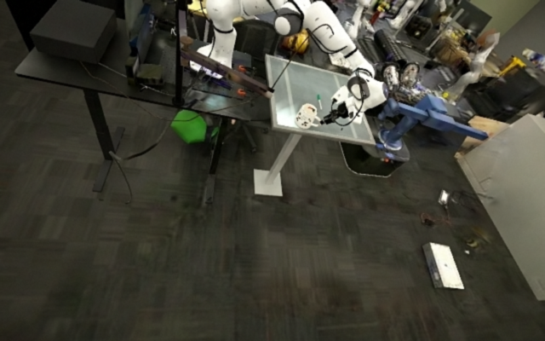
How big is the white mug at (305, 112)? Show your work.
Real span ≈ 12.9 cm
Edge pixels: (304, 104), (309, 127)
Span in the image = √((309 − 304)² + (127 − 104)²) = 24 px
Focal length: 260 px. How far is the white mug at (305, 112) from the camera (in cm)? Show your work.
Depth = focal length × real span ÷ span in the image = 260 × 12.9 ÷ 24 = 139.8 cm
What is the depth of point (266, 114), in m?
2.273
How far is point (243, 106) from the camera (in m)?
1.398
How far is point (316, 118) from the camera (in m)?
1.371
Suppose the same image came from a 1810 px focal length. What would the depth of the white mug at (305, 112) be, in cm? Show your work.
Depth = focal length × real span ÷ span in the image = 1810 × 12.9 ÷ 24 = 972.9 cm
